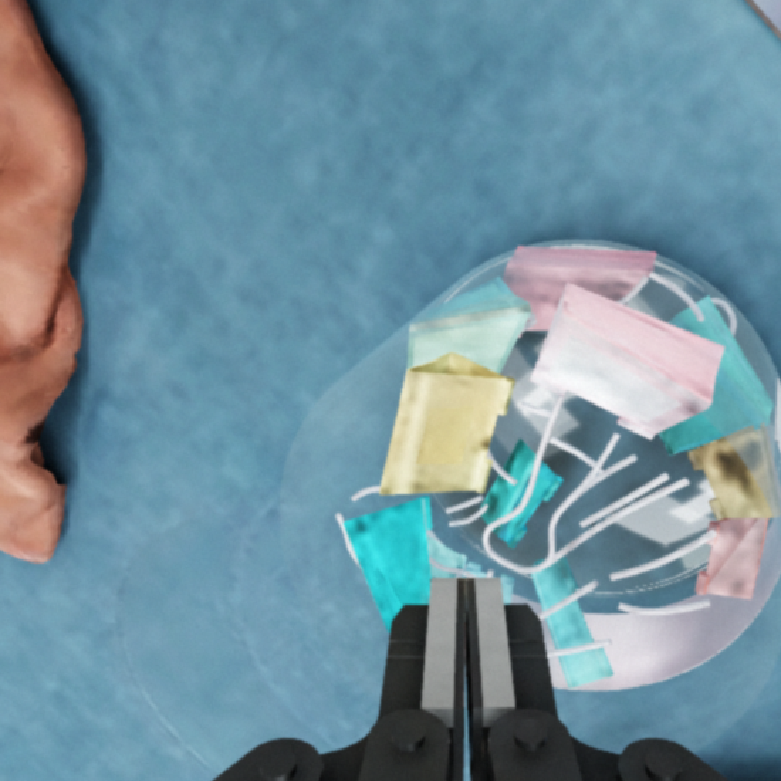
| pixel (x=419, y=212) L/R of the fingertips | left |
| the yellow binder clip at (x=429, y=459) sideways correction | left 0.7cm |
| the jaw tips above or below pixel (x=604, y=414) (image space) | below |
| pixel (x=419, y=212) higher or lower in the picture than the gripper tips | higher |
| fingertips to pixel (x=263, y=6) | 15.2cm |
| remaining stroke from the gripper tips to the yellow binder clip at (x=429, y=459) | 2.9cm |
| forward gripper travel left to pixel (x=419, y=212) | 7.9cm |
